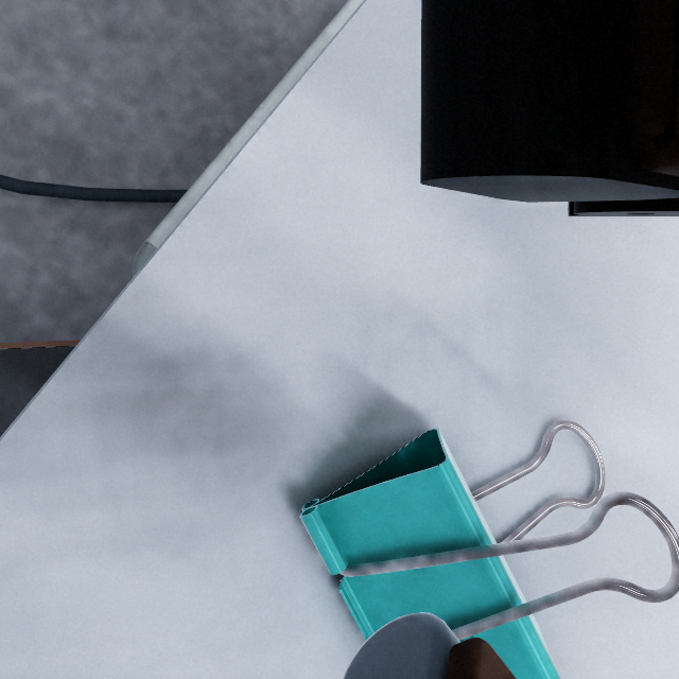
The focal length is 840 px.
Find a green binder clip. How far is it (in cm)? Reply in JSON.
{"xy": [419, 560], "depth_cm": 12.9}
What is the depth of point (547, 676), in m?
0.13
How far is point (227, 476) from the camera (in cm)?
13.4
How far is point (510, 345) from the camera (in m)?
0.15
